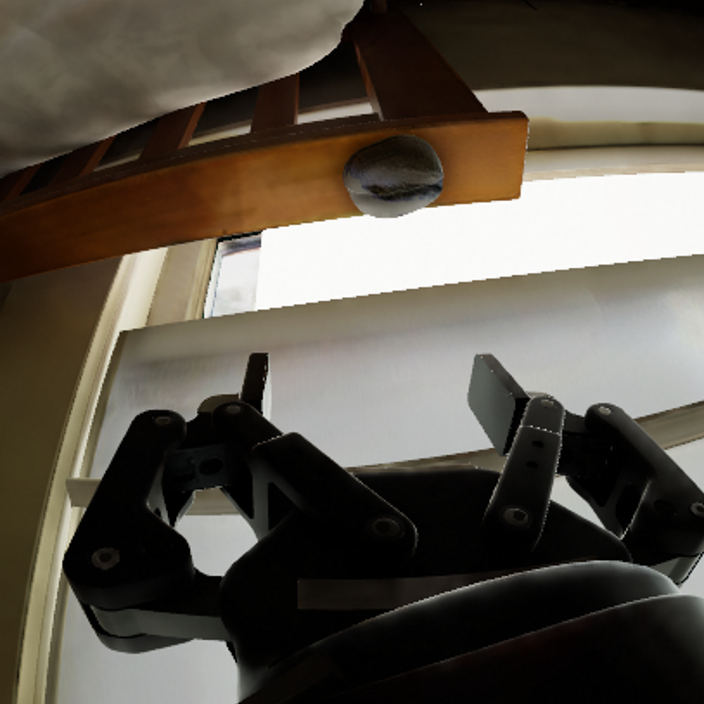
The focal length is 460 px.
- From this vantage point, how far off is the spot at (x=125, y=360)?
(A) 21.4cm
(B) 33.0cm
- B
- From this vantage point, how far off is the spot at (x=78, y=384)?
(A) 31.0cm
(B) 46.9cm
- A
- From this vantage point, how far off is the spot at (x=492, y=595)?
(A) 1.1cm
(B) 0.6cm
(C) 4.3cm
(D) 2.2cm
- C
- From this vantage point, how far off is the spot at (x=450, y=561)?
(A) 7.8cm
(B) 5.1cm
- A
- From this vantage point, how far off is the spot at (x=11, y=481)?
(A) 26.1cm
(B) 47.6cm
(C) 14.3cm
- A
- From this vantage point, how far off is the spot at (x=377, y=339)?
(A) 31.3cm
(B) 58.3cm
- A
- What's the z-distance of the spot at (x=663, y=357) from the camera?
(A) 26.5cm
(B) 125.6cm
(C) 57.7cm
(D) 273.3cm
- A
